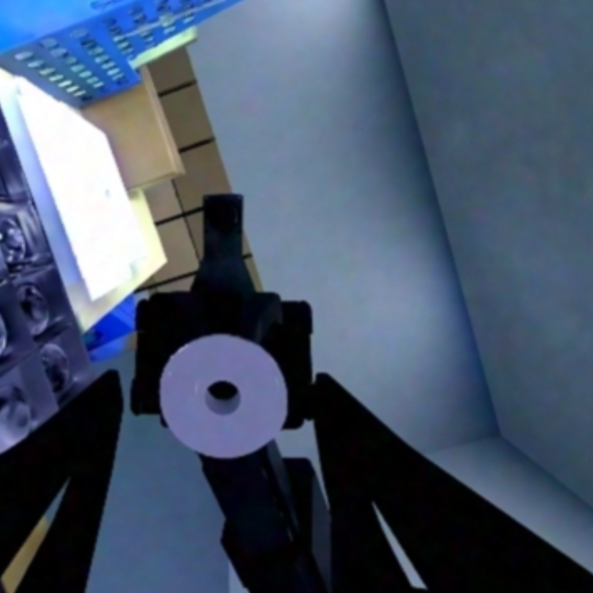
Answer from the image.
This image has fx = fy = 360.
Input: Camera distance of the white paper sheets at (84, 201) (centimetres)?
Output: 35.6cm
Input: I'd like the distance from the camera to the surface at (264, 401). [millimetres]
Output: 118mm
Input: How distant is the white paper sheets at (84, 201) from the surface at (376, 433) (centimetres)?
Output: 40.6cm
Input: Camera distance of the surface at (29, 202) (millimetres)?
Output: 248mm
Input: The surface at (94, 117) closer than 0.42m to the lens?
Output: no
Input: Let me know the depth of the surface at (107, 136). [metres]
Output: 0.556m
